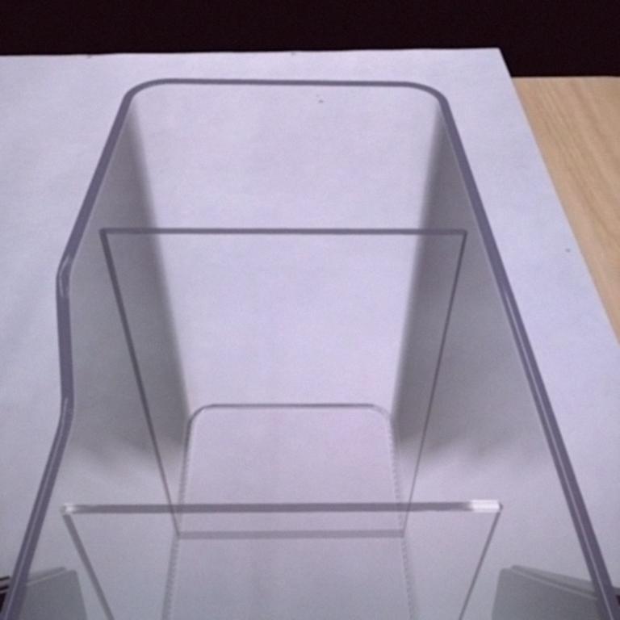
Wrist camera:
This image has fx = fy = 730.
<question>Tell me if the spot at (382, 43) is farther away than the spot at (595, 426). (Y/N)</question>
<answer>Y.</answer>
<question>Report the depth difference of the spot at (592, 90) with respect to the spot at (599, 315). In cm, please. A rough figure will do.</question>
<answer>18 cm.</answer>
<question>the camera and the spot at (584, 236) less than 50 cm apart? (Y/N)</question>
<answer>Y.</answer>
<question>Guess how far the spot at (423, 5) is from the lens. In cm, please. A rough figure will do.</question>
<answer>122 cm.</answer>
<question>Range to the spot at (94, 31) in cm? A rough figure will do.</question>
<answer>123 cm.</answer>
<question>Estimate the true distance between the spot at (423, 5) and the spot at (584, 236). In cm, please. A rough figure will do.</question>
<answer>101 cm.</answer>
